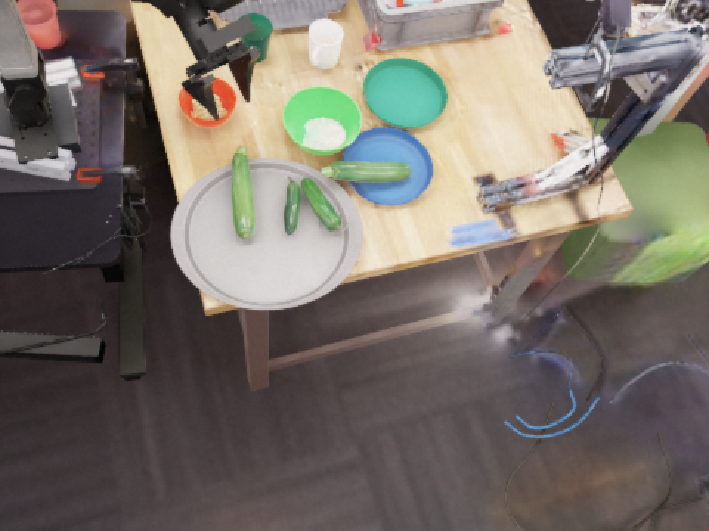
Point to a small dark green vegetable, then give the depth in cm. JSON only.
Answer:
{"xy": [293, 193], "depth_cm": 141.5}

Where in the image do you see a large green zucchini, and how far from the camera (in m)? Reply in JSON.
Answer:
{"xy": [244, 226], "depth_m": 1.366}

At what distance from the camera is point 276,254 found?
4.563ft

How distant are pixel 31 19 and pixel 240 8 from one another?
0.418 meters

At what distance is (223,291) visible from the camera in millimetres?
1347

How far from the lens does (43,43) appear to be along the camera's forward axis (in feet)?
4.933

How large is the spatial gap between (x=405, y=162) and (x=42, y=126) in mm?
684

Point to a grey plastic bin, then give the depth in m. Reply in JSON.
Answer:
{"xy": [436, 15], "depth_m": 1.569}

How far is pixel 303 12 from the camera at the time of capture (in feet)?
5.347

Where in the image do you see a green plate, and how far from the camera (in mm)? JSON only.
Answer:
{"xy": [417, 87], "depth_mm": 1598}

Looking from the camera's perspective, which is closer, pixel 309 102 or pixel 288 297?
pixel 288 297

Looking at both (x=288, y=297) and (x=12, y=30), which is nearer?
(x=12, y=30)

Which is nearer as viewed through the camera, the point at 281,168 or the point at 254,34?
the point at 281,168

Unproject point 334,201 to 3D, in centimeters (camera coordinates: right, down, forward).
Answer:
(-3.9, -12.7, 145.1)

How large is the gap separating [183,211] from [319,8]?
586 millimetres

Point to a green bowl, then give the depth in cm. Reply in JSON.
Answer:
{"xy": [336, 106], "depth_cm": 151.2}

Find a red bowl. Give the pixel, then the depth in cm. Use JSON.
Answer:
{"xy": [219, 90], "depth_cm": 150.9}

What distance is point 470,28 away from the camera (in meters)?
1.669

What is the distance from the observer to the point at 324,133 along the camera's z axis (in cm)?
151.2

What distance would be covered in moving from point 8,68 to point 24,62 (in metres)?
0.029

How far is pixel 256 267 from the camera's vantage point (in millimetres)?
1374

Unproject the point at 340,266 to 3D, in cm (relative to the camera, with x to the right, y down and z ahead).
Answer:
(-2.6, 0.1, 138.4)

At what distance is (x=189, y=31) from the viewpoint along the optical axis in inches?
47.79
